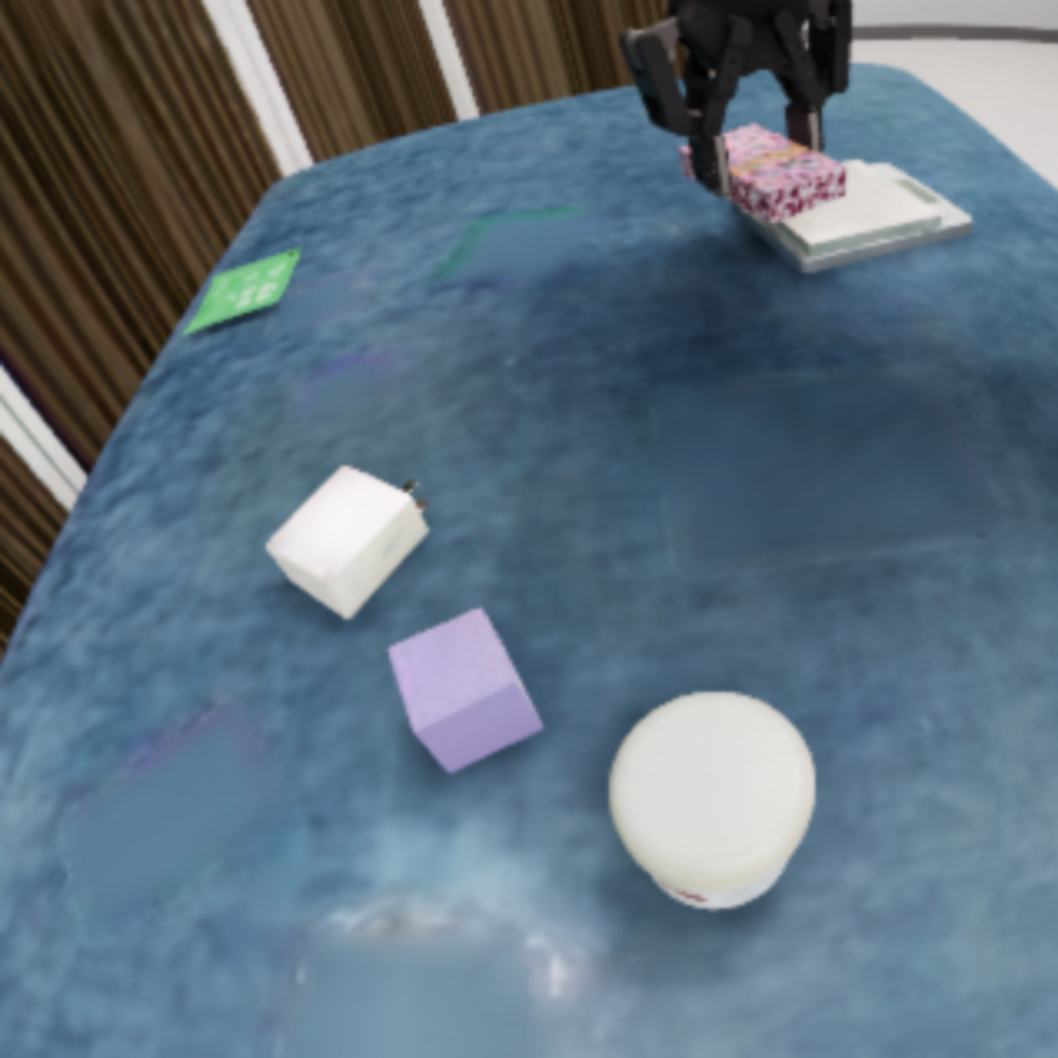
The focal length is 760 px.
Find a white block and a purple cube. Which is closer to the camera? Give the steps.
White block: at (377, 537), depth ≈ 31.6 cm
Purple cube: at (467, 710), depth ≈ 24.3 cm
Comparison: 24.3 < 31.6
Closer: purple cube
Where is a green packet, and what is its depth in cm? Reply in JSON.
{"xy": [267, 287], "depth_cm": 56.0}
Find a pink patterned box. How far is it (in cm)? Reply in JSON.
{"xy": [783, 194], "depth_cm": 34.7}
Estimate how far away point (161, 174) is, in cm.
75.1
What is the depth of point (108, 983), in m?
0.240
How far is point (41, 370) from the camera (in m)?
0.697
